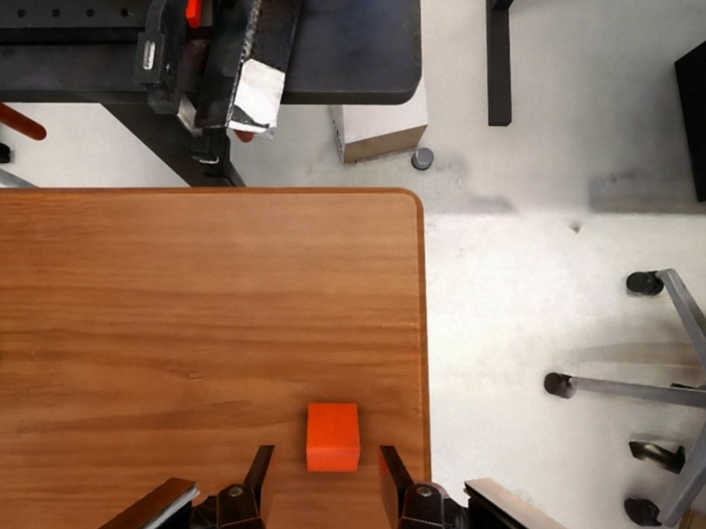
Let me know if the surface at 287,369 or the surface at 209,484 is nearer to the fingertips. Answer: the surface at 287,369
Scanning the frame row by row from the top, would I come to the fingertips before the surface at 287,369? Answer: no
